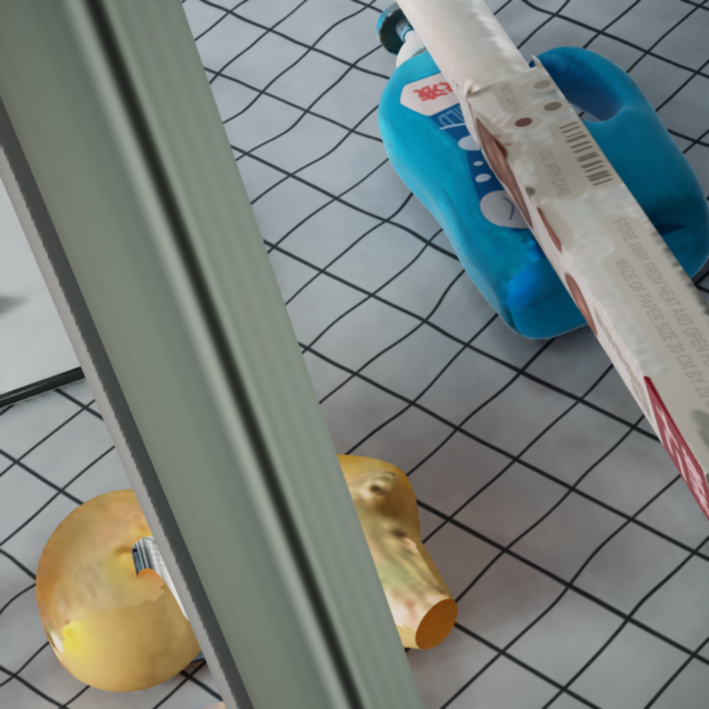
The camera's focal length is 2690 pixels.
| pixel x=10, y=357 or pixel x=408, y=571 farther away | Pixel x=10, y=357. |
| camera-to-pixel x=630, y=203 distance | 1.3 m. |
| 3D dist pixel x=681, y=221 to pixel x=408, y=571 | 0.3 m. |
| depth of pixel x=568, y=201 | 1.3 m. |
| measured distance pixel x=498, y=37 to pixel x=630, y=203 | 0.2 m. |
| pixel x=681, y=221 depth | 1.3 m. |
